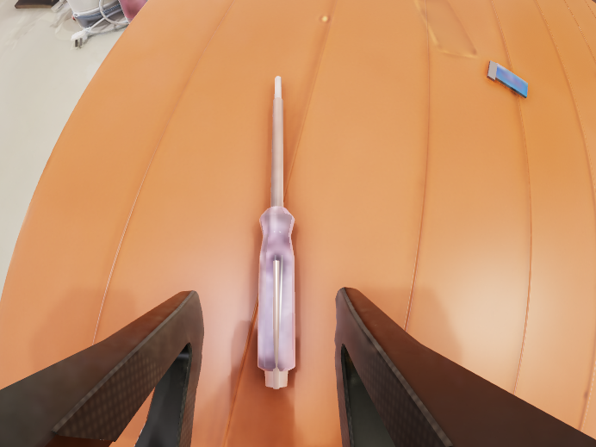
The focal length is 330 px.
Depth order question: does the purple screwdriver @ x=272, y=321 come after the spot at x=88, y=28 going away from the camera?
No

Does the spot at x=391, y=350 or the spot at x=342, y=419 sit farther from the camera?
The spot at x=342, y=419

Find the distance between the spot at x=342, y=419 and the spot at x=418, y=412. Round it.
Roughly 2 inches

Is the spot at x=263, y=253 more than 3 inches from where the picture was taken?
Yes

Say whether the spot at x=127, y=339 is located less than 5 inches from the camera that shot this.
Yes

Which of the spot at x=418, y=412 and the spot at x=381, y=434 is the camera farther from?
The spot at x=381, y=434

